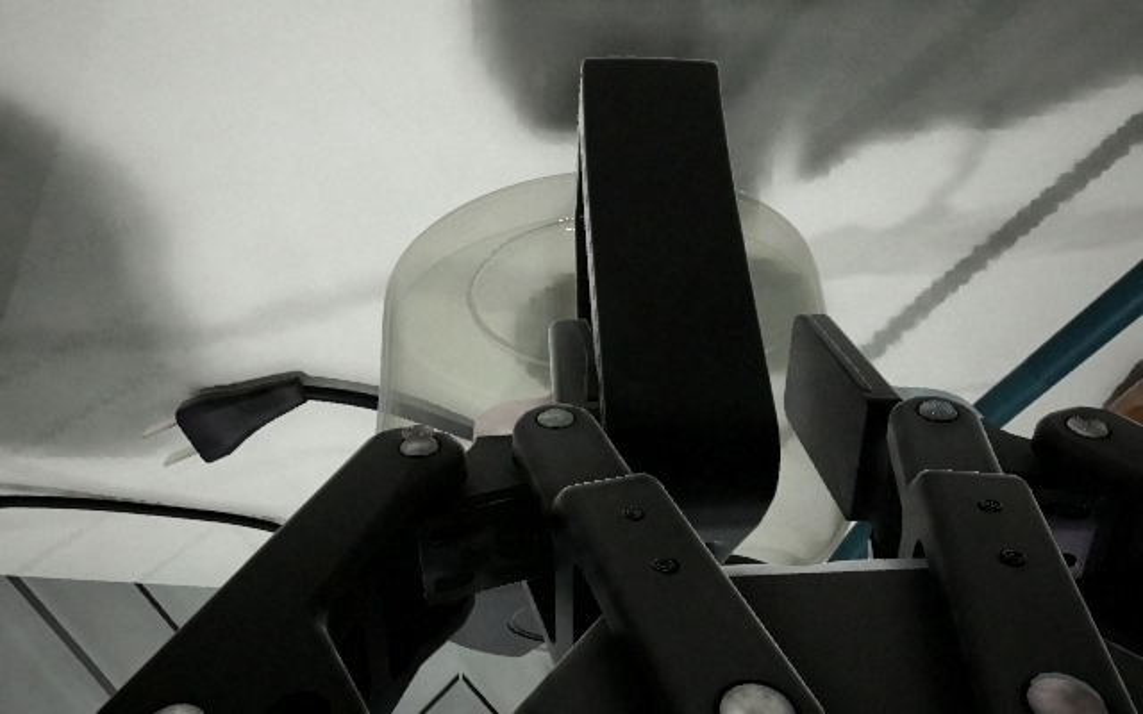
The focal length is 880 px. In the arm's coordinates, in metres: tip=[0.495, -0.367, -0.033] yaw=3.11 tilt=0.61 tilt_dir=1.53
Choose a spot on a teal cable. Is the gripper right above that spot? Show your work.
Teal cable: at (1061, 359)
Spot straight below the gripper: (667, 193)
Error right in the image ≈ 0.090 m
Error up in the image ≈ -0.024 m
Image right, in the arm's axes = (cos(yaw), sin(yaw)) = (cos(3.11), sin(3.11)) = (-1.000, 0.032)
Image up, in the arm's axes = (-sin(yaw), cos(yaw)) = (-0.032, -1.000)
Move = error right × image right + error up × image up = 0.090 × (-1.000, 0.032) + (-0.024) × (-0.032, -1.000) = (-0.089, 0.027) m
Target = tip + move = (0.495, -0.367) + (-0.089, 0.027) = (0.406, -0.340) m
Length of the move = √((-0.089)² + 0.027²) = 0.093 m
Lined up (within 0.02 m)? 0.093 ≥ 0.02, so no
